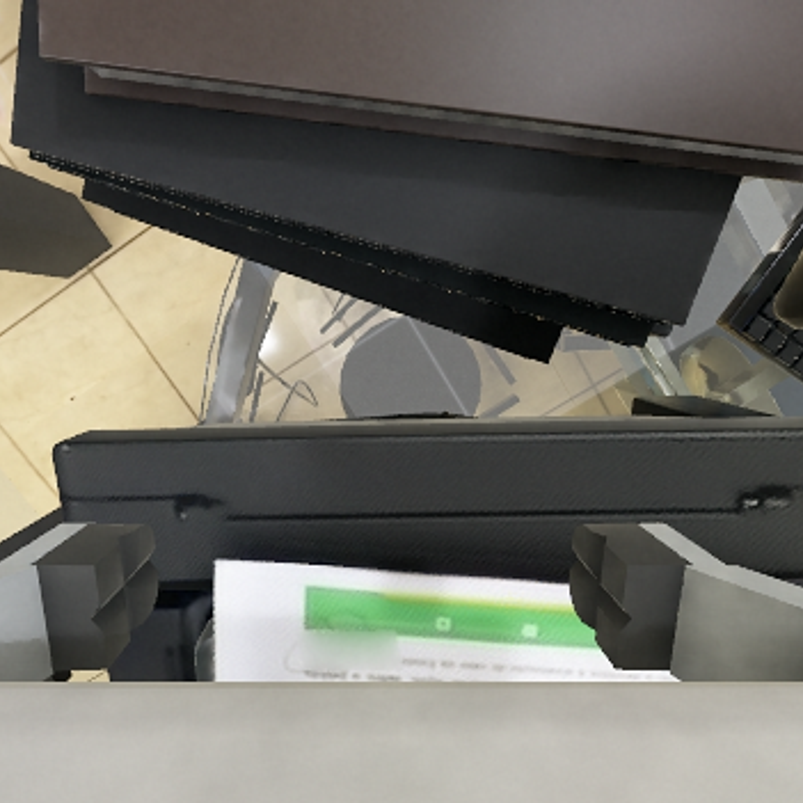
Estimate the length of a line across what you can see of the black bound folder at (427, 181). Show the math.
Physical size ≈ 30.3 cm
Endpoints: (16, 79), (713, 253)
Size in pixels = √((713 - 16)² + (253 - 79)²) = 718 px
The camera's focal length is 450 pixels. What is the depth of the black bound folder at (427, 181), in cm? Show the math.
Depth = focal length × physical size / size in pixels = 450 × 30.3 / 718 = 19.0 cm
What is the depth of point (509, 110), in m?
0.16
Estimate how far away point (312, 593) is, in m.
0.15
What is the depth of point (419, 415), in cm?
40.0
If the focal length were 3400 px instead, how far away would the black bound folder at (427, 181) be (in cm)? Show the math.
Depth = focal length × physical size / size in pixels = 3400 × 30.3 / 718 = 143.5 cm
